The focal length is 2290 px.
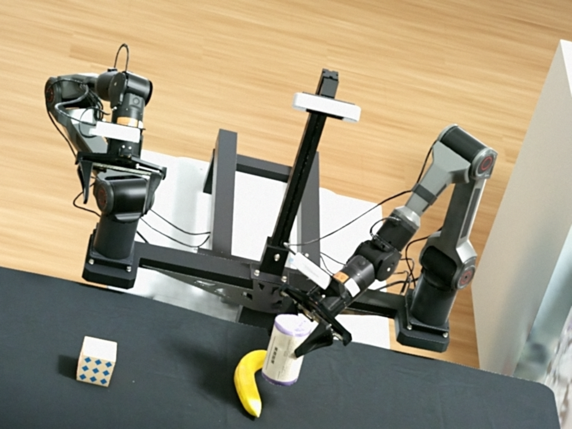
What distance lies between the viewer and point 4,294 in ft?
13.58

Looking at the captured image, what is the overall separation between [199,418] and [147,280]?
596mm

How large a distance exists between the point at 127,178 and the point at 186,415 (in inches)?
19.62

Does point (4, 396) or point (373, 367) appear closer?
point (4, 396)

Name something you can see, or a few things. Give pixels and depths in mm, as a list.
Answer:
- patterned cube (93,366): 3958 mm
- yellow banana (253,404): 4005 mm

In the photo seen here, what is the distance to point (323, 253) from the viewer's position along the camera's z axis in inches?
178.94

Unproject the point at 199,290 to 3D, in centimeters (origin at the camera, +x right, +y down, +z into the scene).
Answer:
(-17.2, 15.0, 453.0)

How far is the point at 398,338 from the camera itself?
430.0 cm

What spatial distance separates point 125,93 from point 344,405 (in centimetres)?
68.7

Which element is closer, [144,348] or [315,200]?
[144,348]

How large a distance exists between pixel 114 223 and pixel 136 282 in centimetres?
33.1

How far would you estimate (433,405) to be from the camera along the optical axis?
13.769 feet

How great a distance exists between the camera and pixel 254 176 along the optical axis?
15.816 ft

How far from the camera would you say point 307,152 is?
4216 millimetres

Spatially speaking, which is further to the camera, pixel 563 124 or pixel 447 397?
pixel 563 124

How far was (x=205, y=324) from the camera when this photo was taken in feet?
13.86

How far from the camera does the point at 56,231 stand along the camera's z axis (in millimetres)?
5770

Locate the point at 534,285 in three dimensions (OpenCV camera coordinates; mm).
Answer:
(584, 166, 5372)
